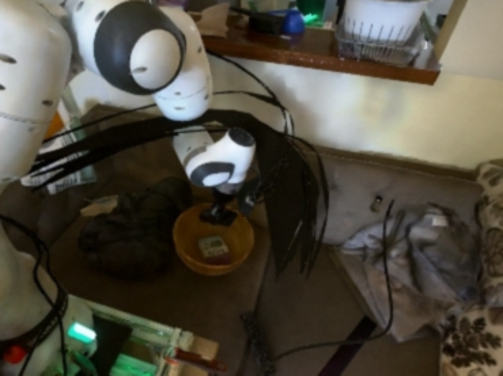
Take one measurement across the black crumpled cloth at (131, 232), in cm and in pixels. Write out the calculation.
Physical size ≈ 31.7 cm
Endpoints: (116, 278), (145, 190)
Size in pixels = √((145 - 116)² + (278 - 190)²) = 93 px
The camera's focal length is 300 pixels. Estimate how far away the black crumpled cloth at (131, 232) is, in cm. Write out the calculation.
Depth = focal length × physical size / size in pixels = 300 × 31.7 / 93 = 102.3 cm
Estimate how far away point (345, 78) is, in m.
1.004
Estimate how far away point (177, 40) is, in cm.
35.0
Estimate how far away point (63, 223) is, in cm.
115.2
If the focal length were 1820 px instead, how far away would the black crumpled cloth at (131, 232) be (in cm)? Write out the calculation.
Depth = focal length × physical size / size in pixels = 1820 × 31.7 / 93 = 620.4 cm
